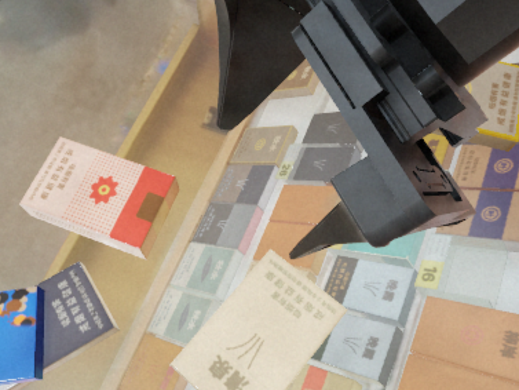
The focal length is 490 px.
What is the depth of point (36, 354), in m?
0.27
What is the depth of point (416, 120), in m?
0.12
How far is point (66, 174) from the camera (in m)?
0.32
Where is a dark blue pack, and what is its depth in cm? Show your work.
Pixel: (73, 320)
Edges: (42, 281), (81, 352)
Span in the image = sqrt((81 - 42)^2 + (352 - 281)^2) = 81 px
True span: about 5.0 cm
Depth = focal length * true span / span in the image = 490 * 5.0 / 81 = 30.2 cm
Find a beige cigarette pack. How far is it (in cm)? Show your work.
Pixel: (256, 352)
Edges: (220, 307), (298, 374)
Span in the image = sqrt((298 - 220)^2 + (374 - 307)^2) = 103 px
True span: about 5.8 cm
Depth = focal length * true span / span in the image = 490 * 5.8 / 103 = 27.6 cm
